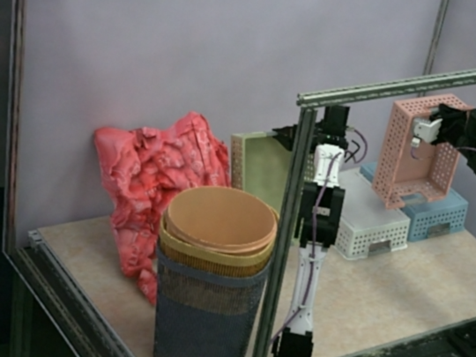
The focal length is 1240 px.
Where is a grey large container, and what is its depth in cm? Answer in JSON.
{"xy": [203, 356], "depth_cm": 271.2}
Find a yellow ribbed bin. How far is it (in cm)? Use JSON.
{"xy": [222, 259], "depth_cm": 254.5}
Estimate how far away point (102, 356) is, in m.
2.870
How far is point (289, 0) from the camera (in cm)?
319.0
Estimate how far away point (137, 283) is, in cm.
297.0
